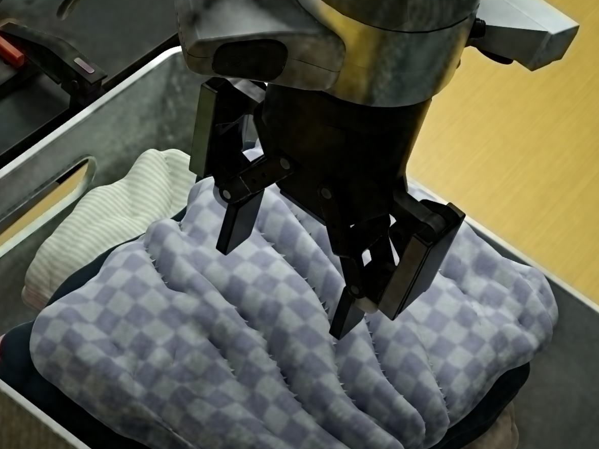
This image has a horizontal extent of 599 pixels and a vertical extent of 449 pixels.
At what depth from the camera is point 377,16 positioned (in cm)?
80.6

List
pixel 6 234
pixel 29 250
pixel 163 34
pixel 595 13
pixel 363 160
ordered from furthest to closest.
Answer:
pixel 595 13, pixel 163 34, pixel 6 234, pixel 29 250, pixel 363 160

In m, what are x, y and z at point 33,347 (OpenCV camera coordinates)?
(-0.140, 0.065, 1.014)

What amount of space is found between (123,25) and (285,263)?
41.9 cm

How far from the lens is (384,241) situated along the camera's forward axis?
0.951m

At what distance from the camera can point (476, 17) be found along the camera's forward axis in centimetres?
89.6

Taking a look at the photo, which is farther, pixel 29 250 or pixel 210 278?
pixel 29 250

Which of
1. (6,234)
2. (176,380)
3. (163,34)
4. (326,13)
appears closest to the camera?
(326,13)

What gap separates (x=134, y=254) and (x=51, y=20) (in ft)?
1.351

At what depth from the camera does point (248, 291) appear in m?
1.048

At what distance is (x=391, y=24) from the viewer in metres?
0.808

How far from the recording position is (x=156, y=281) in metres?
1.044

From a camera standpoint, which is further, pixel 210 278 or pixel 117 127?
pixel 117 127

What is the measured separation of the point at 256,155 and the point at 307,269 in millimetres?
95

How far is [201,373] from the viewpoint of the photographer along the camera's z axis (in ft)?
3.329

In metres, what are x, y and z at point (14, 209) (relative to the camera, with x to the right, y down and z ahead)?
(-0.167, -0.009, 1.133)

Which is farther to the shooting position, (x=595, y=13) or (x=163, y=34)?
(x=595, y=13)

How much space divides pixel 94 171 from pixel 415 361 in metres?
0.270

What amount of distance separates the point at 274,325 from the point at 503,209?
0.399 metres

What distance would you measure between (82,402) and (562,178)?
21.28 inches

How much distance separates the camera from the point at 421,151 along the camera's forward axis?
4.658 ft

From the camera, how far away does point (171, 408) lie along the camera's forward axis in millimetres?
992

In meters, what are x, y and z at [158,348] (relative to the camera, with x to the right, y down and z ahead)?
(-0.074, 0.065, 1.017)
